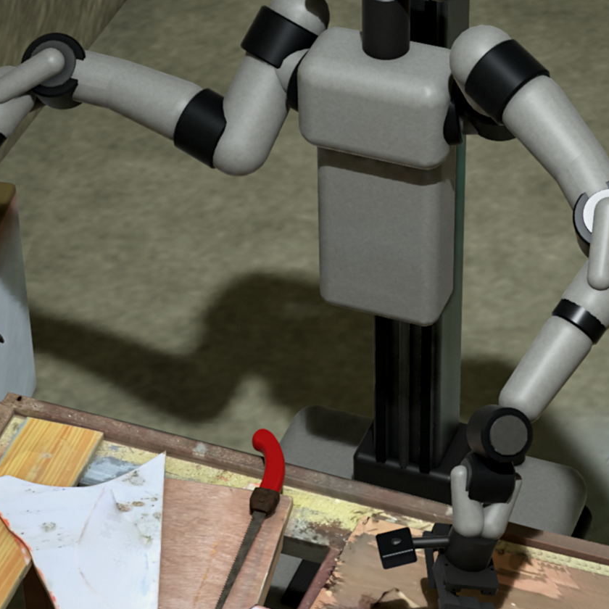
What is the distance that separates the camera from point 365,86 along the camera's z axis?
329.1 cm

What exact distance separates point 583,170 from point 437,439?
0.818 meters

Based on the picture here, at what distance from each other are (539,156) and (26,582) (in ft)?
3.362

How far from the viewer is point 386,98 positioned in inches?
129.35

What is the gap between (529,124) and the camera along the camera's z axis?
3.150 meters

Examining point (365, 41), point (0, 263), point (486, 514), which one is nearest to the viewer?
point (486, 514)

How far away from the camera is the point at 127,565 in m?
3.304

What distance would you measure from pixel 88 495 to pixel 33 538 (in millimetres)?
100

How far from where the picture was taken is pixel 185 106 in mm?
3408

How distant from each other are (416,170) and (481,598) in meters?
0.547

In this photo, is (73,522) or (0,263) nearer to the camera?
(73,522)

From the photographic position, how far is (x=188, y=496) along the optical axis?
340.4 centimetres

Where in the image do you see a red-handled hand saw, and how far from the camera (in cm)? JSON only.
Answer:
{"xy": [274, 481], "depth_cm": 339.0}

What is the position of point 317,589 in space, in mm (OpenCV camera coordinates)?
(17, 354, 3298)

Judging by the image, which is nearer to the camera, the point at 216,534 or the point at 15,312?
the point at 216,534

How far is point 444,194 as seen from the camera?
3.424 m

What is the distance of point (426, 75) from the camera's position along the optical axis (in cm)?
328.2

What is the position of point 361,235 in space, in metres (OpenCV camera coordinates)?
(0.074, -0.090, 3.479)
